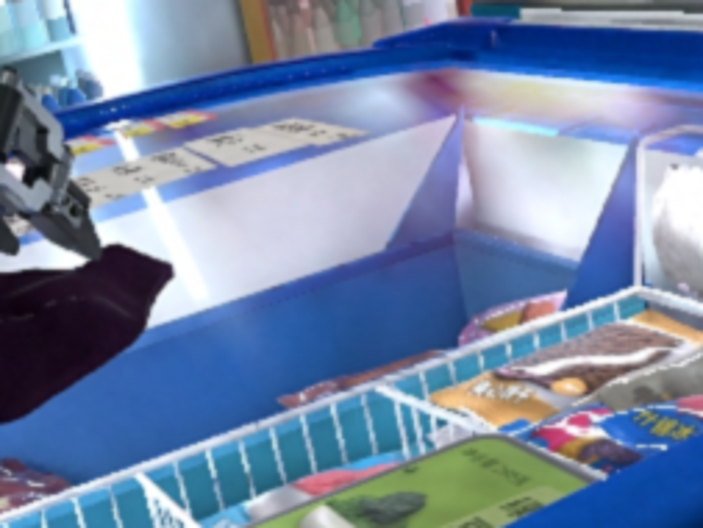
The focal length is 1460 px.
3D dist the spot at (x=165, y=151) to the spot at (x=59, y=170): 48 cm
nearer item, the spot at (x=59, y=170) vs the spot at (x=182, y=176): the spot at (x=59, y=170)
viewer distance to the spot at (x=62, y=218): 56 cm
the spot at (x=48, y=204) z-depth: 53 cm
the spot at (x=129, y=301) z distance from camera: 67 cm
